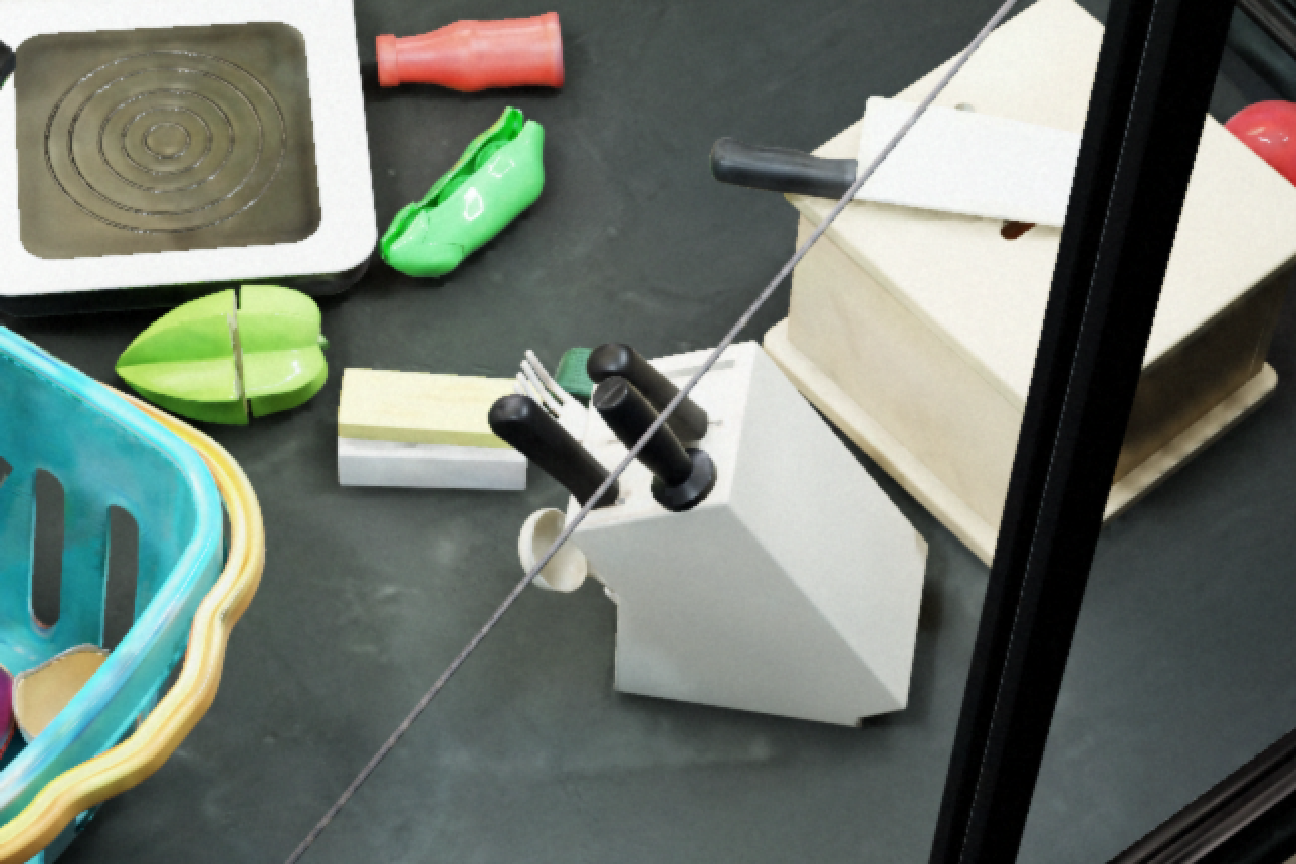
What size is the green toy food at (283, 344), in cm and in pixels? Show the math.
Physical size ≈ 4.6 cm
Opposite edges: (278, 287), (290, 407)
Apparent size = √((290 - 278)² + (407 - 287)²) = 121 px
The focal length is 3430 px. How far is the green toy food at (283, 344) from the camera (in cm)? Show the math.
Depth = focal length · physical size / apparent size = 3430 · 4.6 / 121 = 130.4 cm
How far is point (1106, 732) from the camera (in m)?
1.289
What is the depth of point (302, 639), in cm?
126.7
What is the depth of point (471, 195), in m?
1.357
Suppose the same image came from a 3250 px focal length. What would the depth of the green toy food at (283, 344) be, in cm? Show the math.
Depth = focal length · physical size / apparent size = 3250 · 4.6 / 121 = 123.6 cm
